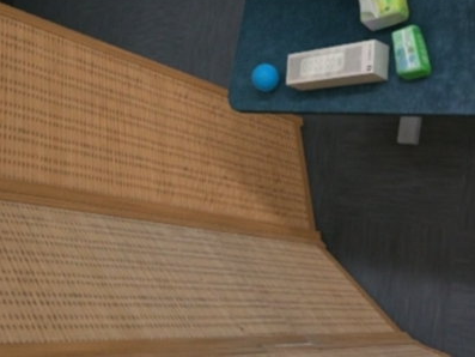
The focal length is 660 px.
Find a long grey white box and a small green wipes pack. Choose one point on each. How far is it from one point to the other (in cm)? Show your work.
Long grey white box: at (358, 58), depth: about 147.1 cm
Small green wipes pack: at (408, 38), depth: about 143.3 cm
Difference across the image: about 11.2 cm
Depth difference = 147.1 - 143.3 = 3.8 cm
Total distance = sqrt(difference across the image^2 + depth difference^2) = sqrt(11.2^2 + 3.8^2) = 11.8 cm
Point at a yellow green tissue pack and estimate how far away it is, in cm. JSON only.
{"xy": [381, 2], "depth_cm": 147.0}
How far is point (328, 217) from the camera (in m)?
2.430
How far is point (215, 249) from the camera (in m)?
1.867
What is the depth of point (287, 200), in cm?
235.3
